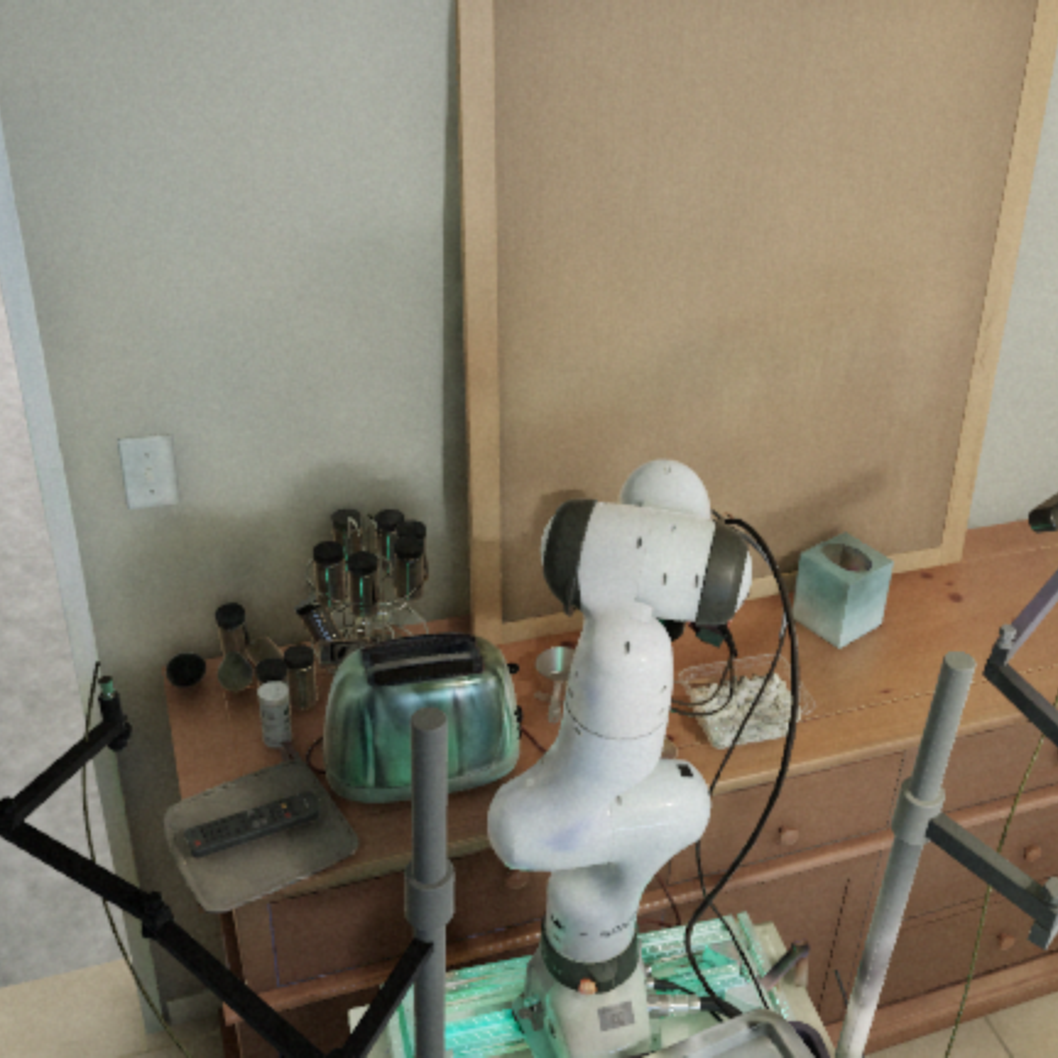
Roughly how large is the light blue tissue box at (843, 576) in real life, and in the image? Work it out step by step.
Physical span: about 18.5 cm
Edge pixels: (830, 643), (851, 536)
Apparent span = sqrt((851 - 830)^2 + (643 - 536)^2) = 109 px
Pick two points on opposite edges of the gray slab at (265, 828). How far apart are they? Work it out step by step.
Physical span: about 21.6 cm
Edge pixels: (183, 875), (328, 792)
Apparent span = sqrt((328 - 183)^2 + (875 - 792)^2) = 167 px
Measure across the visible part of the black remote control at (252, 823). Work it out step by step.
Physical span: about 17.1 cm
Edge pixels: (188, 844), (320, 803)
Apparent span = sqrt((320 - 188)^2 + (844 - 803)^2) = 138 px
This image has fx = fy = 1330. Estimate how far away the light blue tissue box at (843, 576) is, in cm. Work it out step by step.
Distance = focal length * physical span / apparent span = 1330 * 18.5 / 109 = 225.7 cm
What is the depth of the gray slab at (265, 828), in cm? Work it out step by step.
Distance = focal length * physical span / apparent span = 1330 * 21.6 / 167 = 172.0 cm
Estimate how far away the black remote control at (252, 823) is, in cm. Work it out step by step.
Distance = focal length * physical span / apparent span = 1330 * 17.1 / 138 = 164.8 cm
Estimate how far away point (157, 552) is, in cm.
193.6
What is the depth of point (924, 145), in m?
1.990
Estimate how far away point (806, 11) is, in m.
1.818
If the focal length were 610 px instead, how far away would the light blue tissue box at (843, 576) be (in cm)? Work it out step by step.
Distance = focal length * physical span / apparent span = 610 * 18.5 / 109 = 103.5 cm
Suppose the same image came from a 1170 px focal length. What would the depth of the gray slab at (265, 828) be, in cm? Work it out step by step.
Distance = focal length * physical span / apparent span = 1170 * 21.6 / 167 = 151.3 cm
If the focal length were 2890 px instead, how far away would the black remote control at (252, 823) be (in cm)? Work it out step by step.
Distance = focal length * physical span / apparent span = 2890 * 17.1 / 138 = 358.1 cm
